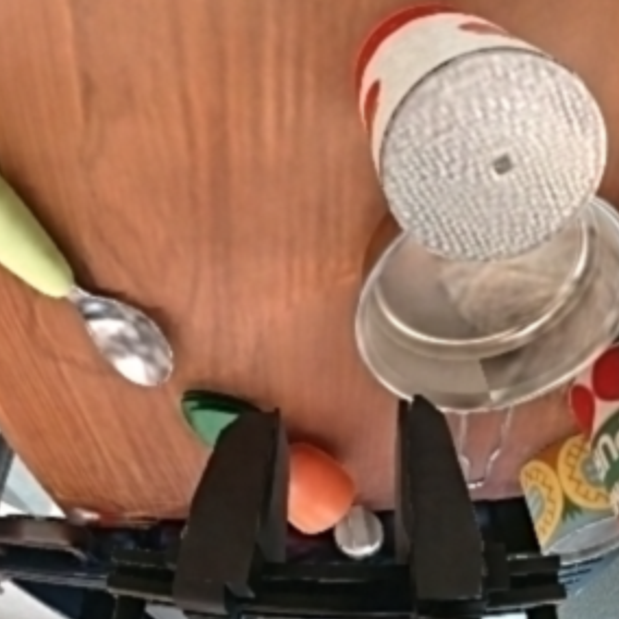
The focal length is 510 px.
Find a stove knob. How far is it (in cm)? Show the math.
Position in the image: (367, 530)
Edge pixels: (335, 529), (381, 529)
Span in the image = 381 - 335 = 46 px
Real span ≈ 2.7 cm
Depth = focal length × real span / span in the image = 510 × 2.7 / 46 = 29.9 cm
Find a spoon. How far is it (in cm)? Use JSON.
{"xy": [144, 349], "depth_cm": 18.5}
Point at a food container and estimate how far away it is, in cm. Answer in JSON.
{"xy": [476, 120], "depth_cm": 8.2}
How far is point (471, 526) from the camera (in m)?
0.095
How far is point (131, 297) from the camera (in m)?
0.173
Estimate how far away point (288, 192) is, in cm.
15.3
